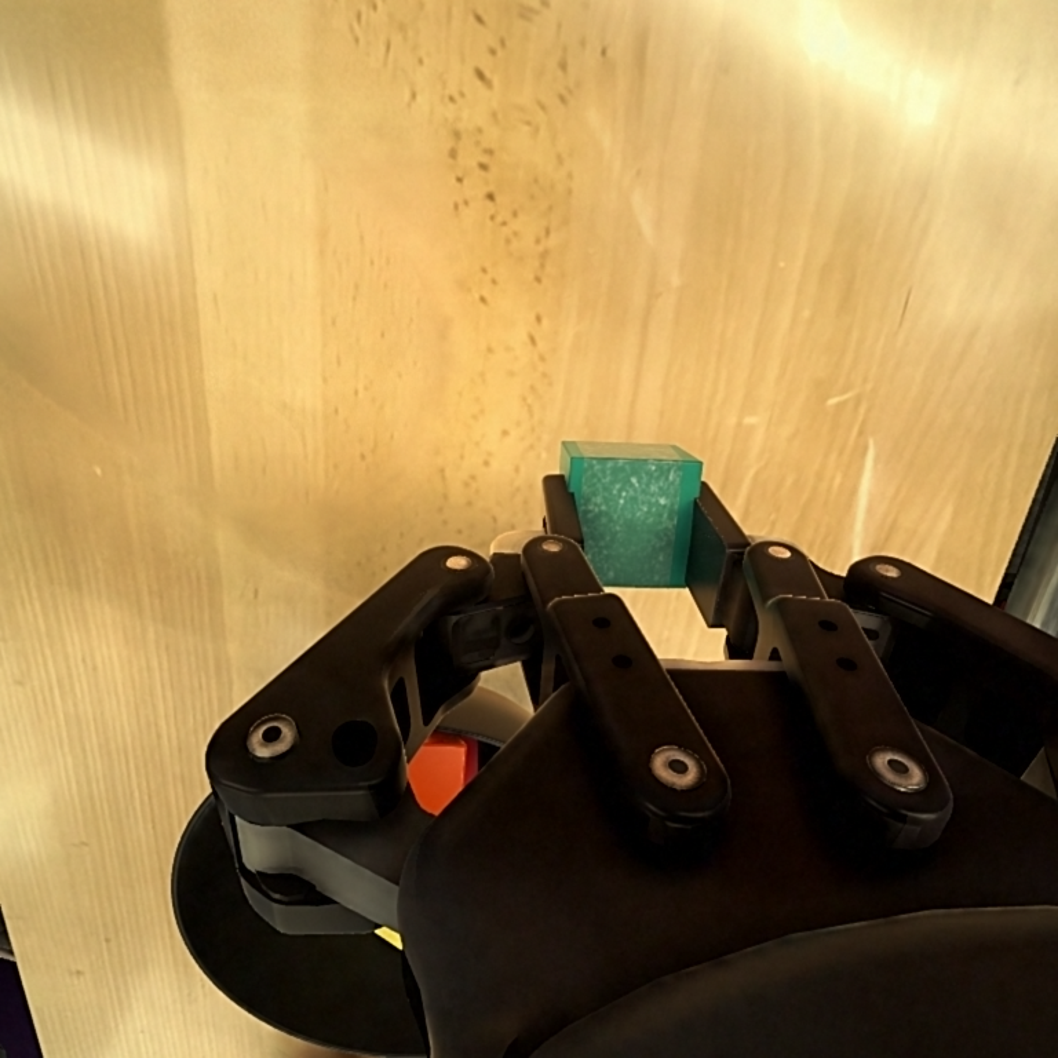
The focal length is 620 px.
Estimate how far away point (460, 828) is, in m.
0.067
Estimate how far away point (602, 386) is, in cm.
23.1
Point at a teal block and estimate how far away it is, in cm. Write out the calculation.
Position in the image: (650, 482)
Edges: (627, 588), (632, 442)
Size in the image = √((632 − 627)² + (588 − 442)²) = 146 px
Physical size ≈ 3.8 cm
Depth = focal length × physical size ÷ size in the image = 620 × 3.8 ÷ 146 = 16.1 cm
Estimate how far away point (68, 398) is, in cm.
22.6
